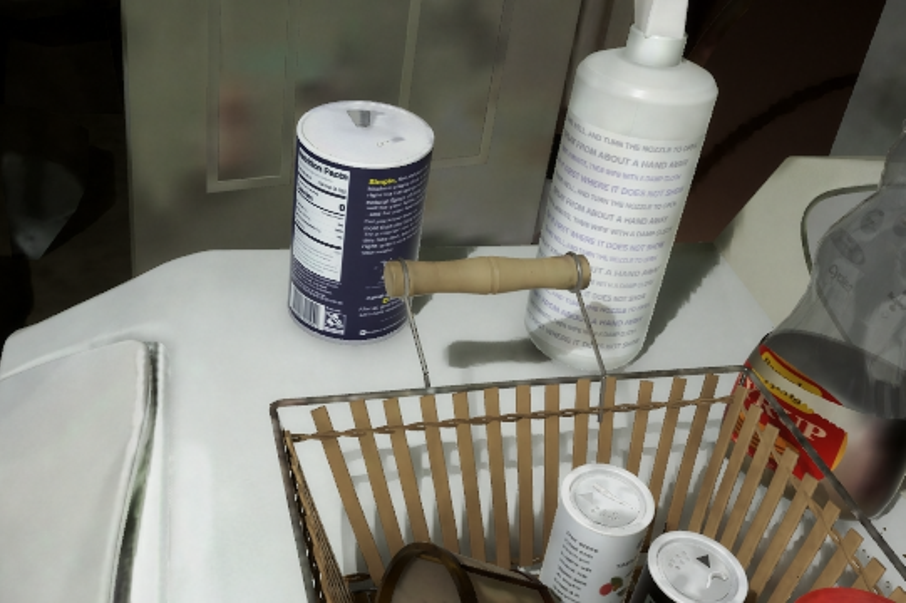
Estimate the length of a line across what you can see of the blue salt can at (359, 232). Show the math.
Real size ≈ 15.9 cm
Edges: (353, 344), (367, 100)
Apparent size = √((367 - 353)² + (344 - 100)²) = 244 px
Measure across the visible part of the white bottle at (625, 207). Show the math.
Real size ≈ 8.0 cm
Edges: (551, 186), (678, 223)
Apparent size = √((678 - 551)² + (223 - 186)²) = 132 px
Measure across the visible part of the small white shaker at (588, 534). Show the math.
Real size ≈ 4.0 cm
Edges: (553, 526), (641, 547)
Apparent size = √((641 - 553)² + (547 - 526)²) = 90 px
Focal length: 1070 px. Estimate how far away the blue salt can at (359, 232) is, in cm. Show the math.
Distance from the camera = focal length × real size / apparent size = 1070 × 15.9 / 244 = 69.7 cm
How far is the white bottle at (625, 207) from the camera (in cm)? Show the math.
Distance from the camera = focal length × real size / apparent size = 1070 × 8.0 / 132 = 64.8 cm
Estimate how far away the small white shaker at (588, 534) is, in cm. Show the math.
Distance from the camera = focal length × real size / apparent size = 1070 × 4.0 / 90 = 47.6 cm
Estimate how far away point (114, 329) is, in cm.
75.1
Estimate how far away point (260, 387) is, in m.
0.666
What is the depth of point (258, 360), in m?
0.688
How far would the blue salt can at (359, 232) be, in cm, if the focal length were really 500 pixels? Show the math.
Distance from the camera = focal length × real size / apparent size = 500 × 15.9 / 244 = 32.6 cm
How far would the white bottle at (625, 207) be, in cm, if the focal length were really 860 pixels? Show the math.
Distance from the camera = focal length × real size / apparent size = 860 × 8.0 / 132 = 52.1 cm
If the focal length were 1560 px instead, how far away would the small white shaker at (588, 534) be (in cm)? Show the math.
Distance from the camera = focal length × real size / apparent size = 1560 × 4.0 / 90 = 69.3 cm
